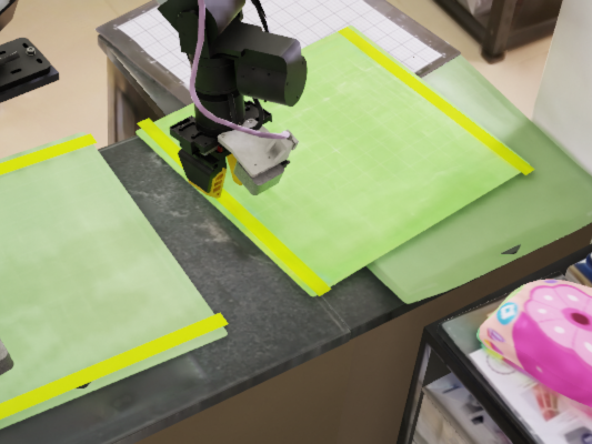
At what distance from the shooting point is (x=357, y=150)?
1800mm

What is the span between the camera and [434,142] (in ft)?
5.962

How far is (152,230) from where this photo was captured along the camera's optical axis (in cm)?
168.2

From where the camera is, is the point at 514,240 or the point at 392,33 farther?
the point at 392,33

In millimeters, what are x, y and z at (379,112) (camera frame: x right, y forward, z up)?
(106, 1849, 139)

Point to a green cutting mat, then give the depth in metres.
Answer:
(513, 220), 1.745 metres

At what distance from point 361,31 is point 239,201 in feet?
1.222

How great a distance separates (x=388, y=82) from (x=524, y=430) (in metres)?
0.589

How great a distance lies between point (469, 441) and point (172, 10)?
1.851ft

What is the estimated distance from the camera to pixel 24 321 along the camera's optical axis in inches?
61.99

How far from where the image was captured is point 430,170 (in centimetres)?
178.3

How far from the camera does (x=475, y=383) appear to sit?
1527mm

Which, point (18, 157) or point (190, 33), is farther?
point (18, 157)

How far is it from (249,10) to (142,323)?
0.567 metres

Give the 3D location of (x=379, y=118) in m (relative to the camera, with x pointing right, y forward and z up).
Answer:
(0.106, 1.842, 0.132)

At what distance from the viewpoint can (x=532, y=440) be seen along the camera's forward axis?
57.35 inches

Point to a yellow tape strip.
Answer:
(80, 376)

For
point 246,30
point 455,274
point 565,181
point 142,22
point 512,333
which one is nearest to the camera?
point 512,333

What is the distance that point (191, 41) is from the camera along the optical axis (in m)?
1.542
